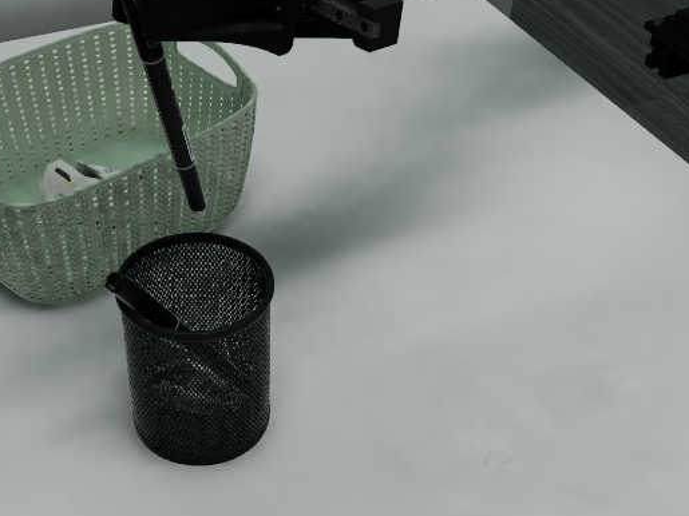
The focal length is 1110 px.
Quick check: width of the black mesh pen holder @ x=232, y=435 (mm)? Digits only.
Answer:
76
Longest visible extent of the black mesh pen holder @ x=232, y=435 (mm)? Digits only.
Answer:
130
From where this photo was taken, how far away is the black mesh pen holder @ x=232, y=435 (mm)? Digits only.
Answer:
617
